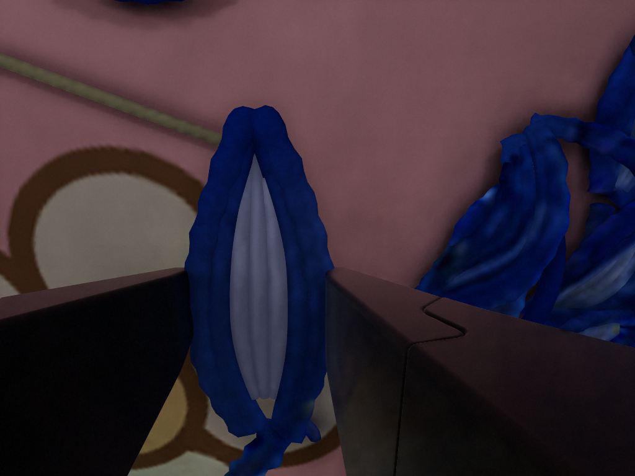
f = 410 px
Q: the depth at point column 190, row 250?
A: approx. 0.075 meters
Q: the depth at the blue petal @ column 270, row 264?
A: approx. 0.076 meters
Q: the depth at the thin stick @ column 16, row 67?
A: approx. 0.108 meters
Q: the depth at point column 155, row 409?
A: approx. 0.065 meters
